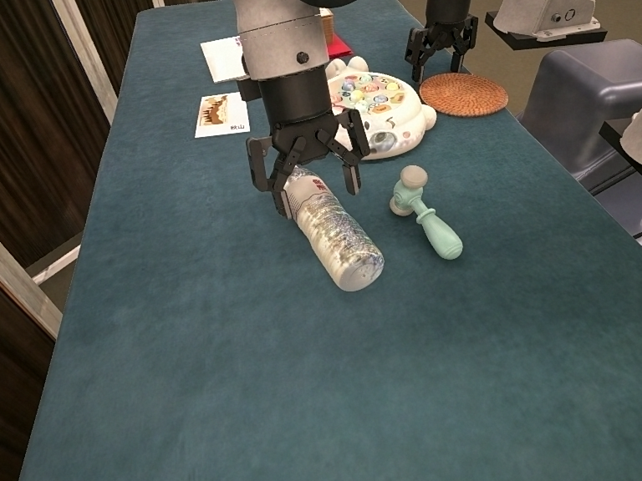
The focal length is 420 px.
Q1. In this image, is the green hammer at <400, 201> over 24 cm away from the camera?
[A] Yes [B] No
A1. A

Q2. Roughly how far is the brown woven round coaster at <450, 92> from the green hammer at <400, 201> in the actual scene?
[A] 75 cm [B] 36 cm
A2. B

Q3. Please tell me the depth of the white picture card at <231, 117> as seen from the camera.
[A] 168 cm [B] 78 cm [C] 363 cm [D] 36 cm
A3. B

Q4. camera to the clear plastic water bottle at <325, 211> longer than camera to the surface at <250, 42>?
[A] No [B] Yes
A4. B

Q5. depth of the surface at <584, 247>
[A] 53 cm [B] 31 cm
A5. A

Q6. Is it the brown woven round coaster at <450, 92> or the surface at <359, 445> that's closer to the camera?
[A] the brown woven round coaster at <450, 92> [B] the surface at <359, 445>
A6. B

